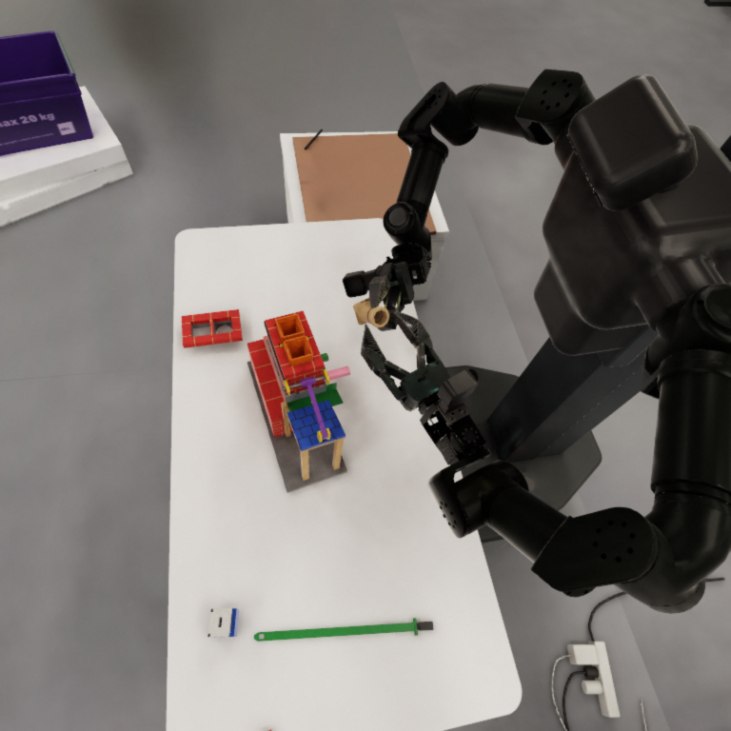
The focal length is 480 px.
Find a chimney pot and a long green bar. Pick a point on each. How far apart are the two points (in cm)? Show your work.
Chimney pot: pixel (377, 319), depth ≈ 87.7 cm
Long green bar: pixel (352, 631), depth ≈ 86.6 cm
Difference in the image plane ≈ 56.1 cm
Depth difference = 87.7 - 86.6 = 1.1 cm
Straight-line distance = √(difference in the image plane² + depth difference²) = √(56.1² + 1.1²) = 56.1 cm
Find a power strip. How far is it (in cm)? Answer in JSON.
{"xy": [604, 685], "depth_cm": 149.6}
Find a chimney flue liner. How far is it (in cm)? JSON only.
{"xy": [293, 329], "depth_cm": 90.1}
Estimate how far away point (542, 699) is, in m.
1.51
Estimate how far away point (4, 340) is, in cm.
198.1
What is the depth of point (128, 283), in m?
2.17
